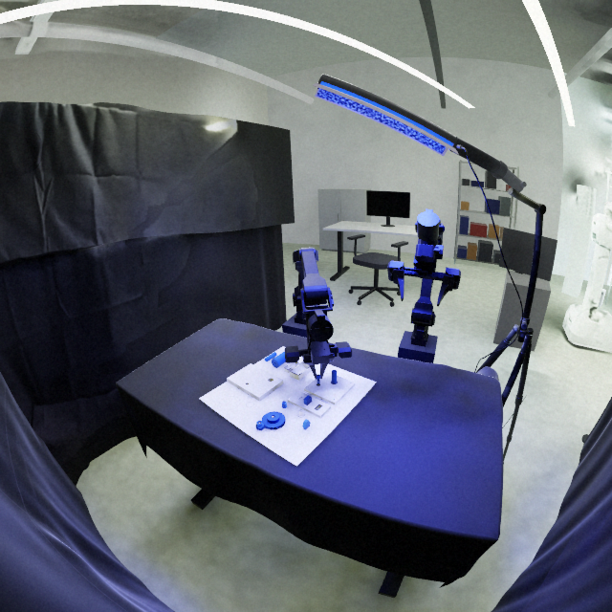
Input: The light stand near (393,112) and the white task board near (269,391): how much farther off is the second one, in inches?
Output: 10.4
Input: what is distance between the spot at (283,437) and the spot at (430,340)
Answer in inches.
Output: 27.7
Input: How far is the spot at (260,540) from where the picture was taken, in inches?
Output: 39.9
Input: how far between the white task board near (269,391) and the light stand near (393,112)
Answer in inches.
Output: 32.2
Input: Out of the spot at (221,522) and the spot at (283,437), which one is the farther away?
Output: spot at (221,522)
Input: Out of the spot at (259,343) and the spot at (285,487), which is closer in?
Output: spot at (285,487)
